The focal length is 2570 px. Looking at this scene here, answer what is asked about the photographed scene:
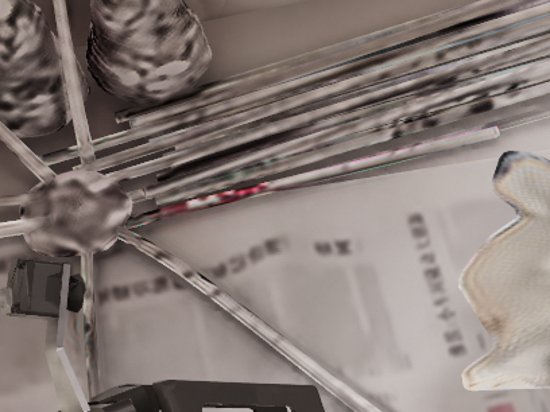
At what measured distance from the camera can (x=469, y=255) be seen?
56.11 inches

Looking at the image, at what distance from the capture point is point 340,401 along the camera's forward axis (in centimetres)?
136.4

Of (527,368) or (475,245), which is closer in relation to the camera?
(527,368)

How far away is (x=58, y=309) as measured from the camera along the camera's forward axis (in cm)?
116.4

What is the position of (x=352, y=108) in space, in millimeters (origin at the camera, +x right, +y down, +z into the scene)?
(45, -57, 1489)

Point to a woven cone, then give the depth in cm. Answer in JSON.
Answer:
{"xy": [134, 43], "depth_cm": 148.5}

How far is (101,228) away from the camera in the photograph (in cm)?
143.9

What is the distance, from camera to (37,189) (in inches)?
57.63

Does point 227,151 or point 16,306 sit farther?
point 227,151

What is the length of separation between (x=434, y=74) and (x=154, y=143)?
0.551ft

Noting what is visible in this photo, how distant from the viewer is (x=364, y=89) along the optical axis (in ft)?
4.934

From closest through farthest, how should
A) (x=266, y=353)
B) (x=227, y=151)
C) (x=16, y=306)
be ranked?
(x=16, y=306) < (x=266, y=353) < (x=227, y=151)

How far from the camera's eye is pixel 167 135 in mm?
1493

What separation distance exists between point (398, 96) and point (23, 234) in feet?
0.770

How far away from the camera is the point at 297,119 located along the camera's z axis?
148.3 cm

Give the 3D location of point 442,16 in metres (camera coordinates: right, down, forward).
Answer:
(0.100, -0.113, 1.535)

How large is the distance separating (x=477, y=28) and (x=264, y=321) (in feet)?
0.772

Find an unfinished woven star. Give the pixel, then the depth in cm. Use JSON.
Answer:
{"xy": [66, 203], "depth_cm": 145.2}

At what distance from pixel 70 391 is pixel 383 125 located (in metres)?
0.382
